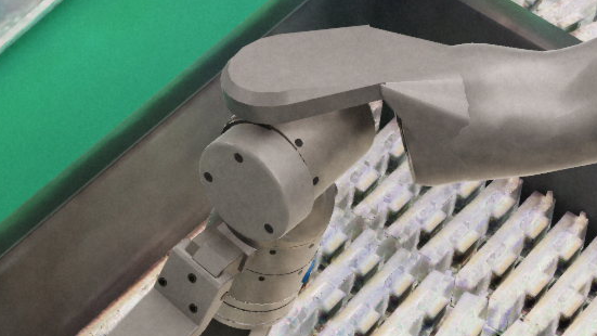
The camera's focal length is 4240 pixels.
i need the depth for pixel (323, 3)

244 cm.

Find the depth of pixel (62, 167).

252 cm.

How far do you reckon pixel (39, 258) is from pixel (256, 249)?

21 cm.

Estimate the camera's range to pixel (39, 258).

229 cm.

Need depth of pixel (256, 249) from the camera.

212 cm.

